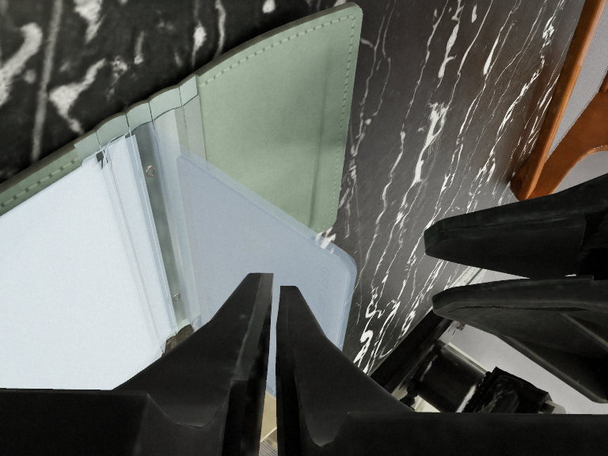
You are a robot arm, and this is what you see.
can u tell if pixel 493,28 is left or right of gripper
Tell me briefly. Easy: right.
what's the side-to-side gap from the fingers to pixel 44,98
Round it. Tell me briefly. It comes to 5 cm to the left.
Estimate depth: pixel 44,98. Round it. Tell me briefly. Its depth is about 13 cm.
